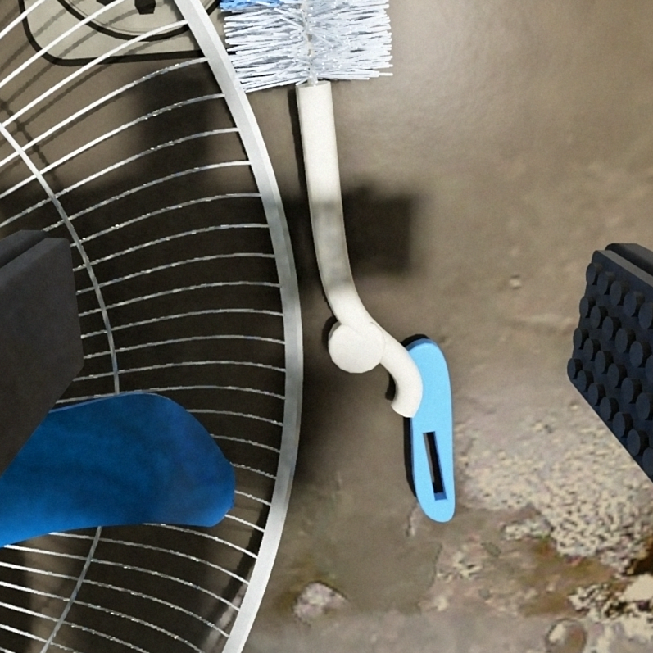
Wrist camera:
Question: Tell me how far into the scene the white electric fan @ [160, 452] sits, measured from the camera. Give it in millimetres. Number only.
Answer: 214

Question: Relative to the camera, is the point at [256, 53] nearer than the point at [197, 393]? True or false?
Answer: True

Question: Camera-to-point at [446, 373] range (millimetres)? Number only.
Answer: 261

